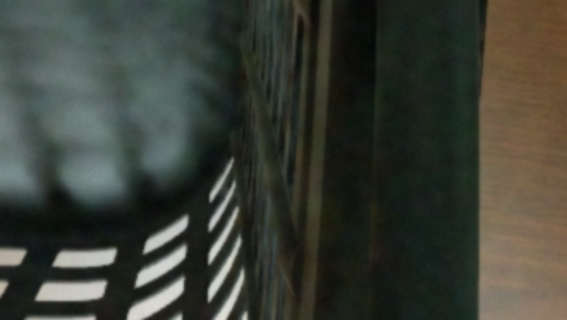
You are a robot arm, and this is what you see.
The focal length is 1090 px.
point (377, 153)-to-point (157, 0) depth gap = 26.1 cm.
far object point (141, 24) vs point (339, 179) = Point (141, 24).
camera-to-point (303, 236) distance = 14.4 cm.
